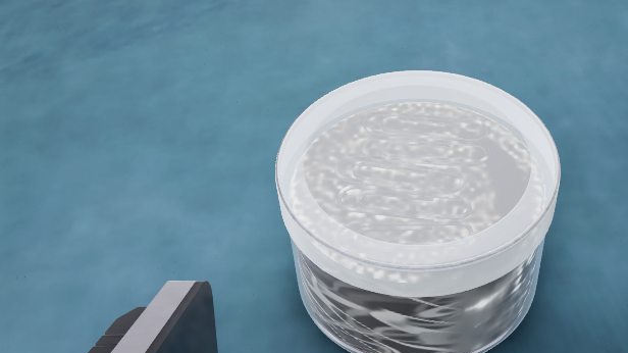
- lateral gap from the jaws to point [524, 4] (centimeters; count right as positive): +3.1
- fingers-to-point [524, 4] vertical offset, gripper frame (centimeters; use signs: + is up): +4.7
- remaining fingertip advance to point [524, 4] (centimeters): 14.8
